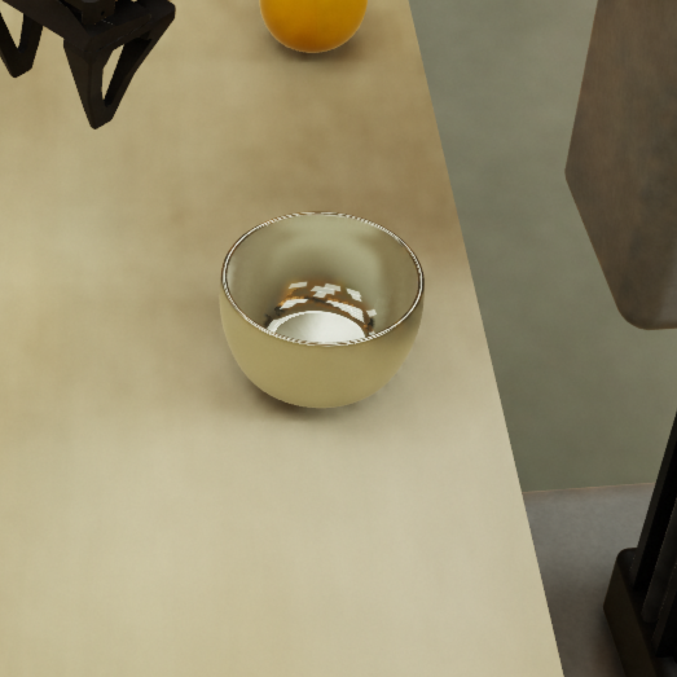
grip width for the bowl (centimeters): 10.8
depth to the bowl (centimeters): 94.1
